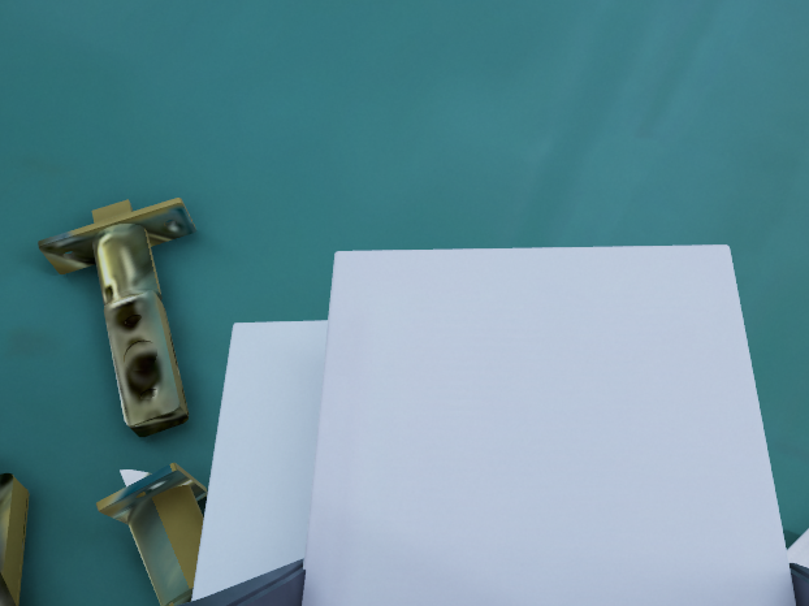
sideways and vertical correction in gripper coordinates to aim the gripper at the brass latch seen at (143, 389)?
It's 140 mm left and 113 mm down in the gripper's frame.
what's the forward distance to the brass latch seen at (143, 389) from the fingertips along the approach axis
171 mm from the fingertips.
